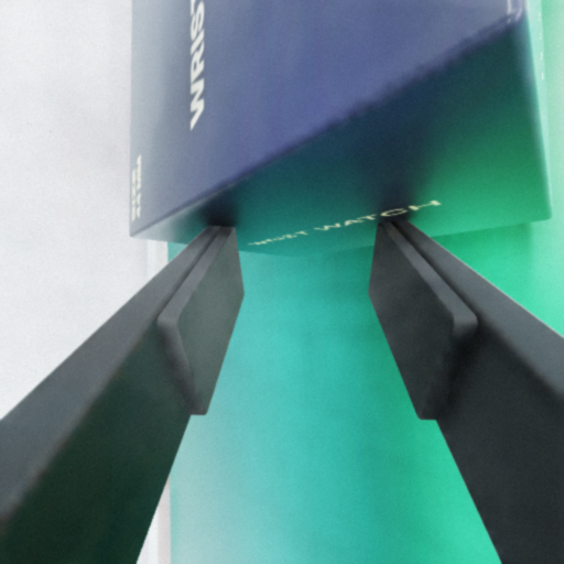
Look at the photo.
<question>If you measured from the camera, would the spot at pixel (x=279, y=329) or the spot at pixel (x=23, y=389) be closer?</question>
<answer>The spot at pixel (x=279, y=329) is in front.</answer>
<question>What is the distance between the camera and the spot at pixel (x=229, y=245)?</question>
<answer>The camera is 67mm from the spot at pixel (x=229, y=245).</answer>
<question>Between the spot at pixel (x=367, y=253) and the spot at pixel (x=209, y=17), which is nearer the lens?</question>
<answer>Pretty sure it's the spot at pixel (x=209, y=17).</answer>
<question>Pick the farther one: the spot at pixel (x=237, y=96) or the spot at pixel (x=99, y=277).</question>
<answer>The spot at pixel (x=99, y=277) is farther.</answer>
